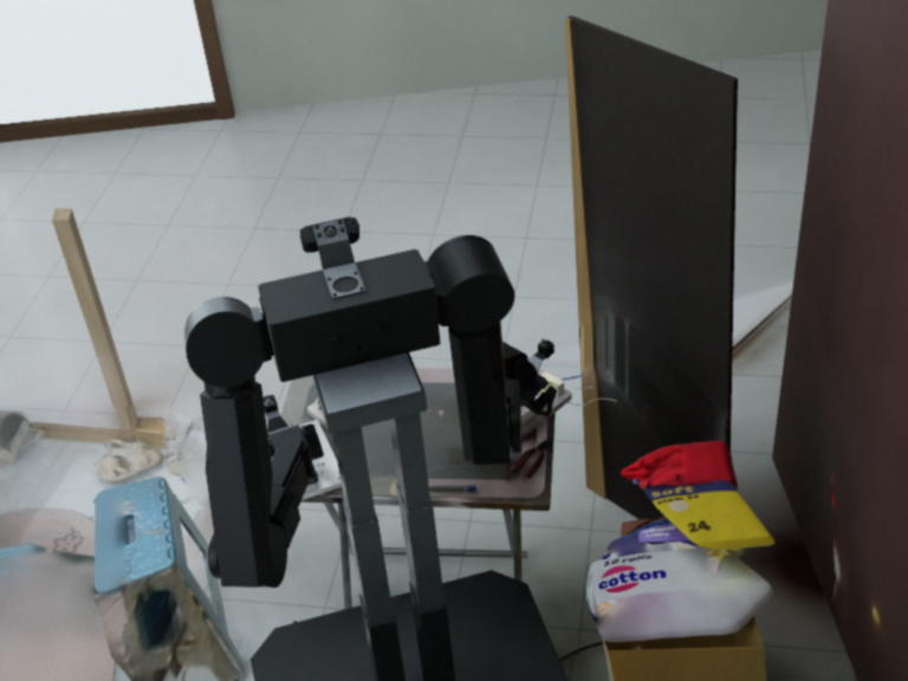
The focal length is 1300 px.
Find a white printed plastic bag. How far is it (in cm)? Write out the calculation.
Position in the image: (681, 589)
Endpoints: (586, 600), (770, 586)
Span in the image = sqrt((770 - 586)^2 + (600 - 586)^2) = 185 px
True span ≈ 35.6 cm
Distance = focal length * true span / span in the image = 1300 * 35.6 / 185 = 250.2 cm
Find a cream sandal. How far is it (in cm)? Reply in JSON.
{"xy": [138, 459], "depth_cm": 349.2}
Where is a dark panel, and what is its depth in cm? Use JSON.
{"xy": [656, 351], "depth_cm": 285.6}
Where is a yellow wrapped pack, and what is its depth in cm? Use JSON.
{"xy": [722, 514], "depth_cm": 253.4}
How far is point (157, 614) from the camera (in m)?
2.756
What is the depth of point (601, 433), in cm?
317.3
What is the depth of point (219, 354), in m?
1.978
